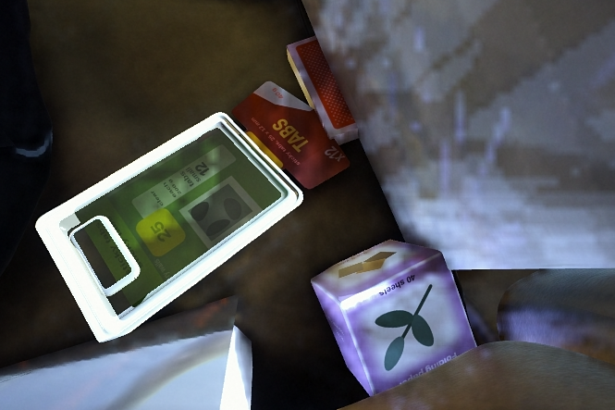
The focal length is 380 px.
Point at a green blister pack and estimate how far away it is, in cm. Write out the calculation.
Position in the image: (139, 260)
Edge pixels: (67, 284), (325, 131)
Size in the image = √((325 − 67)² + (284 − 131)²) = 300 px
Real size ≈ 18.8 cm
Depth = focal length × real size ÷ size in the image = 380 × 18.8 ÷ 300 = 23.8 cm
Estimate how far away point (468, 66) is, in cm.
11.1
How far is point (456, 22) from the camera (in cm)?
10.9
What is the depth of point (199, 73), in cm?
31.0
